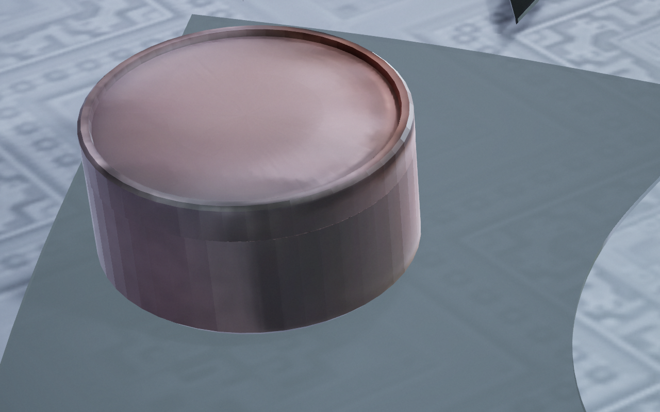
How far is the pink round tin seen at (261, 294) from point (393, 253) in centimetres? Answer: 3.9
From where the camera sits, does point (351, 92) lie nearer than point (592, 22)? Answer: yes
I want to know how far point (96, 182) is from the camera. I need it in centimetres. Answer: 59.8
Quick one: depth of the pink round tin seen at (261, 294) in centimetres? Answer: 59.3
What distance separates point (311, 96) from the camera in centimetres? Answer: 62.1
